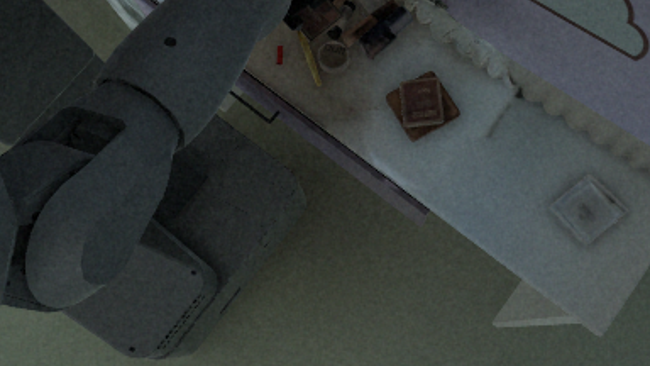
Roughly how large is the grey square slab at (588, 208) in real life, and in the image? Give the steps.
Actual size ≈ 8.0 cm
Edges: (567, 230), (607, 190)
Size in pixels = √((607 − 567)² + (230 − 190)²) = 57 px
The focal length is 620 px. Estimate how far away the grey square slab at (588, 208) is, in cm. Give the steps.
Depth = focal length × actual size ÷ size in pixels = 620 × 8.0 ÷ 57 = 87.0 cm
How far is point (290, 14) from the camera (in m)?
0.820
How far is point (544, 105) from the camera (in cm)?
89.9
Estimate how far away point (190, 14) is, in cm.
55.2
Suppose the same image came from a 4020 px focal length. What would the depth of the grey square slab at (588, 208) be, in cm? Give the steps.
Depth = focal length × actual size ÷ size in pixels = 4020 × 8.0 ÷ 57 = 564.2 cm
